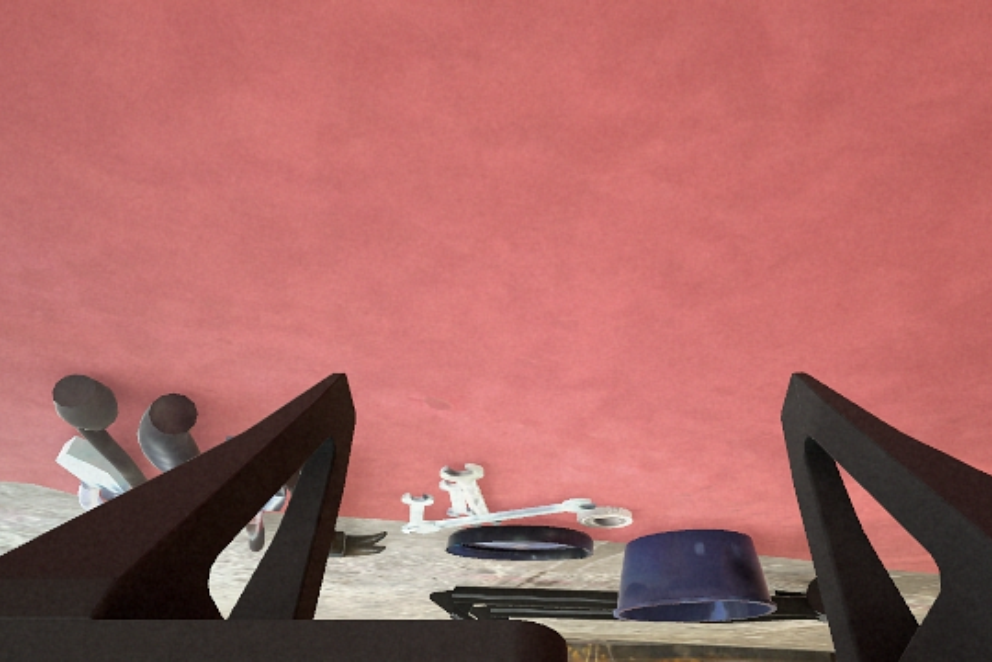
Approach-axis distance from fingertips to the shallow round disc at pixel (550, 536), please. (in millimetres) 219 millimetres ahead.
How far should the hand move laterally to line up with the shallow round disc at pixel (550, 536), in millimetres? Close to 9 millimetres left.
Based on this wrist cam shot, is the silver spanner at pixel (423, 528) left of where the TCP is now? yes
Compare the long silver spanner at pixel (463, 480) and the spot at (792, 221): which is nearer the fingertips? Nearer: the spot at (792, 221)
